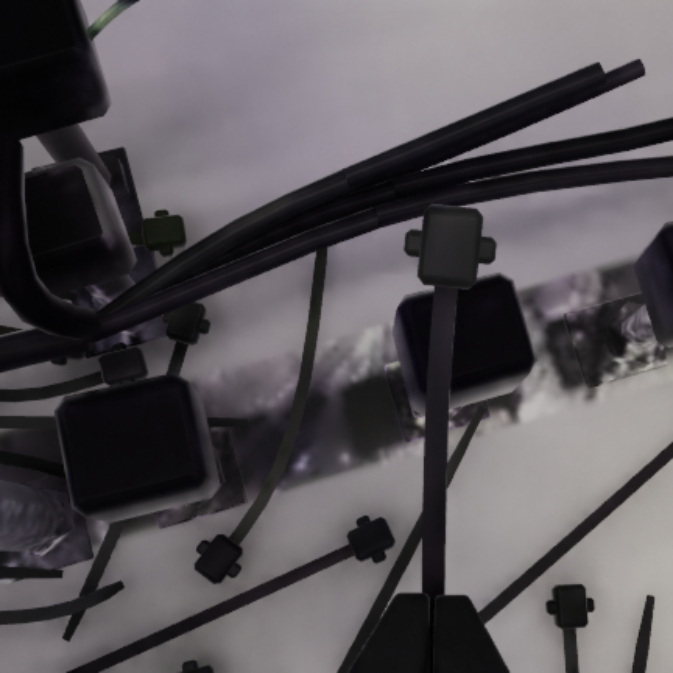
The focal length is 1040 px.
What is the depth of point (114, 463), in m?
0.17
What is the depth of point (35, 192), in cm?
17.7
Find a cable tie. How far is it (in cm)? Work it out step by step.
Position in the image: (158, 229)
Opposite edges: (141, 224), (186, 241)
Apparent size = sqrt((186 - 141)^2 + (241 - 224)^2) = 48 px
Actual size: about 1.1 cm
Distance = focal length * actual size / apparent size = 1040 * 1.1 / 48 = 23.8 cm
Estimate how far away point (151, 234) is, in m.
0.24
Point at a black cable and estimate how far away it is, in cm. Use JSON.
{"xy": [399, 193], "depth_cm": 18.7}
